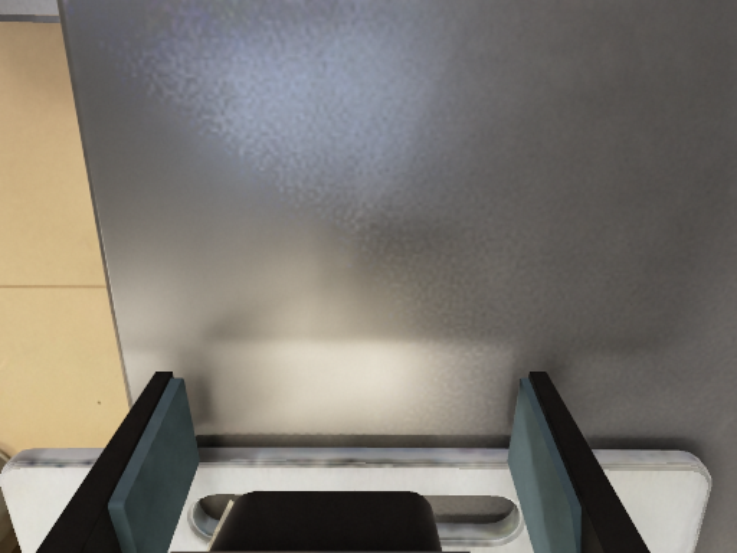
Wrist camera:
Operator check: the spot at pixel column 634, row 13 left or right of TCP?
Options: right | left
right

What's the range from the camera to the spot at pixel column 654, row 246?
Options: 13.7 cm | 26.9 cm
13.7 cm

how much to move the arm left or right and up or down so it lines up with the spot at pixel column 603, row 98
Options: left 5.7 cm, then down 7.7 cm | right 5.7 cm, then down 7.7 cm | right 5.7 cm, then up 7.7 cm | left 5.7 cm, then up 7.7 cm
right 5.7 cm, then up 7.7 cm

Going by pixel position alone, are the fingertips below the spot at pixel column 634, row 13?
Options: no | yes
yes

